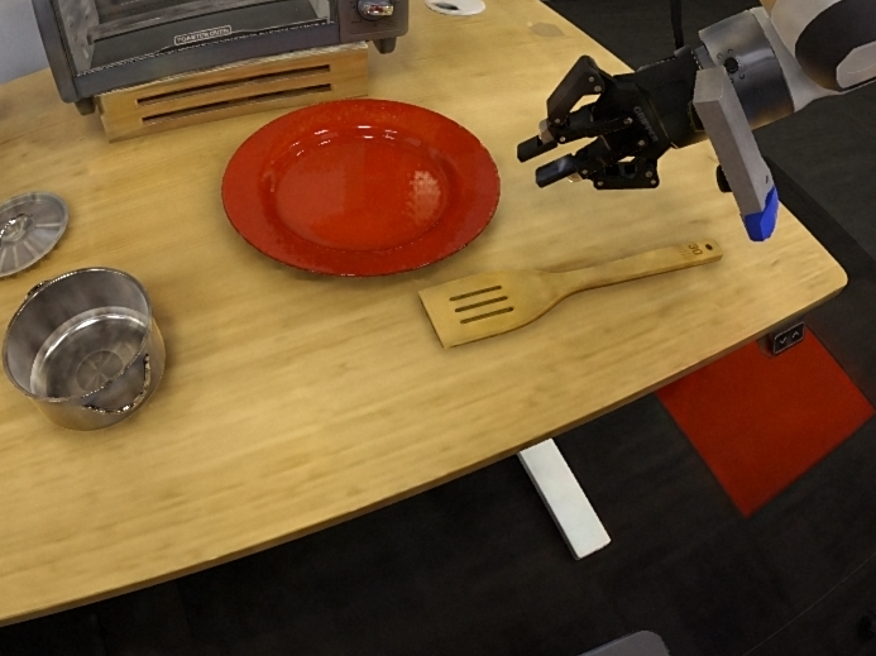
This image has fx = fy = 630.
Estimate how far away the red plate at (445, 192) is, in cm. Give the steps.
Actual size ≈ 25.4 cm
Opposite edges: (221, 188), (500, 188)
Size in pixels = 500 - 221 = 279 px
Distance from the camera = focal length · actual size / size in pixels = 630 · 25.4 / 279 = 57.4 cm
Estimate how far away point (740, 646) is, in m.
0.995
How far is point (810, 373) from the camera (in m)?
1.393
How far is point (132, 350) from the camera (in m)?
0.470
